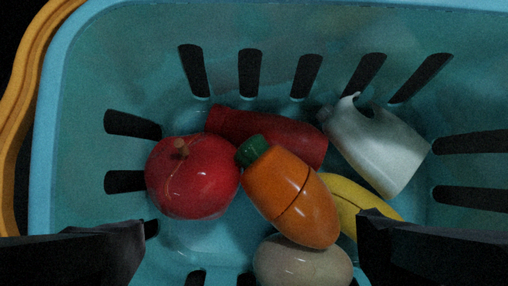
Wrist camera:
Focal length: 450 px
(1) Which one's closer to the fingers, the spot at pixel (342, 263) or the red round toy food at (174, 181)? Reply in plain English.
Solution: The red round toy food at (174, 181) is the nearer one.
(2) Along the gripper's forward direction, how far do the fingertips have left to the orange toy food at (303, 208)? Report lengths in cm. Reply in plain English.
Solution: Still 10.5cm.
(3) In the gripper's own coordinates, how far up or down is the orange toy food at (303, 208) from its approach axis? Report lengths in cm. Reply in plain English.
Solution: For the arm to point straight at the orange toy food at (303, 208), its up/down shift in the tool frame is 3.7cm down.
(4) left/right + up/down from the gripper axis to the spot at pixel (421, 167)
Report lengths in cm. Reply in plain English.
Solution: The in-plane displacement from the gripper axis to the spot at pixel (421, 167) amounts to 11.7cm right and 3.6cm down.
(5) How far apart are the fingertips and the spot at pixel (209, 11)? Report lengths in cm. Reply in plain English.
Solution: roughly 10.5cm
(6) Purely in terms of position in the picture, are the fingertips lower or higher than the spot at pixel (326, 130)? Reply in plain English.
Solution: In the picture, the fingertips appear lower than the spot at pixel (326, 130).
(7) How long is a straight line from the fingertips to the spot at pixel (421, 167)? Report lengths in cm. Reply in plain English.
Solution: The spot at pixel (421, 167) is 21.0cm away.
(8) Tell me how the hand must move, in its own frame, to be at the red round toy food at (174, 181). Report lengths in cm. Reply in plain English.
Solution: Using the gripper's own axes, the move from the fingertips to the red round toy food at (174, 181) is 4.2cm left, 2.4cm down and 11.3cm forward.
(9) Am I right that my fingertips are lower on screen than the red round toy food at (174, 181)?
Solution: Yes.
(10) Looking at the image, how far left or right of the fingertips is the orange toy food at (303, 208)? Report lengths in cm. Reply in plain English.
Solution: Close to 3.0cm right.
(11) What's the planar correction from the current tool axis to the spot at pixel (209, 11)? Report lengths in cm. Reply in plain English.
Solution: In the gripper frame, pointing the fingers straight at the spot at pixel (209, 11) calls for a shift of 1.7cm left and 6.6cm up.
